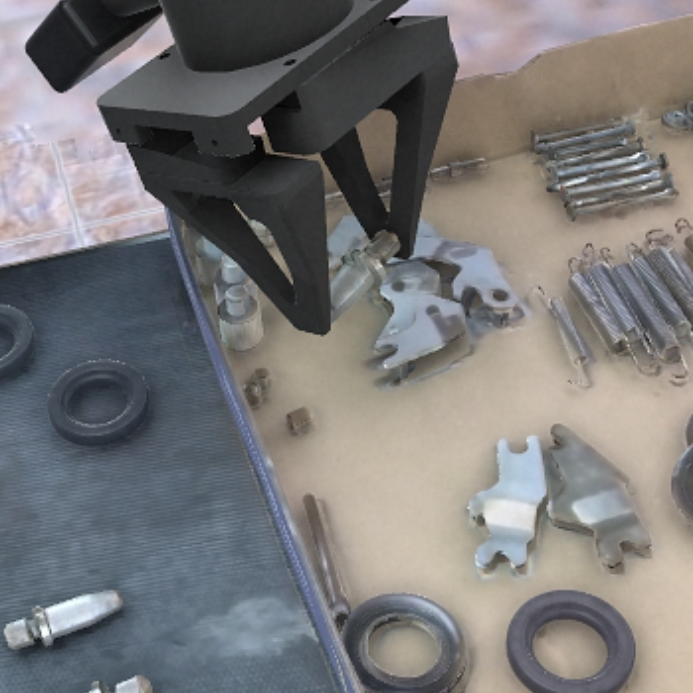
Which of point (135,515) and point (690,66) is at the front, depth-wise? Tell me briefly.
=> Point (135,515) is nearer.
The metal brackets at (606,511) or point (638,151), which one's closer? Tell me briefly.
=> That would be the metal brackets at (606,511).
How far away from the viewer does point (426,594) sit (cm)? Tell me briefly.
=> That's 50.5 cm.
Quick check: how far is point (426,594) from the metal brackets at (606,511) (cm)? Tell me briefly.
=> About 7.6 cm.
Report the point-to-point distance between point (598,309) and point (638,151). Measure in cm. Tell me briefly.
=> They're about 11.9 cm apart.
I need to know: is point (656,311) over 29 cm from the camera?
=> yes
